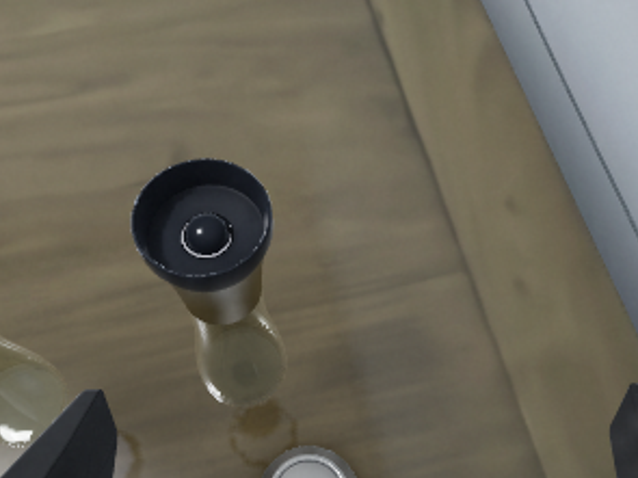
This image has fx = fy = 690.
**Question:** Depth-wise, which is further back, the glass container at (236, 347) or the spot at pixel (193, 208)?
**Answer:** The glass container at (236, 347)

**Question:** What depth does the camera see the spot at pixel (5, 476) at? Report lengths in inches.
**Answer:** 3.6 inches

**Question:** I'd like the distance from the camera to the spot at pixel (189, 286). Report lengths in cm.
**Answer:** 28.2 centimetres

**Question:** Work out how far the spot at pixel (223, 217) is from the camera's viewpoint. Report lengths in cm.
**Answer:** 31.0 centimetres

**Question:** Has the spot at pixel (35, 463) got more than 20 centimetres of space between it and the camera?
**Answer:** No

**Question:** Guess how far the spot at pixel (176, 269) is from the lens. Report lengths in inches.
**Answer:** 11.6 inches

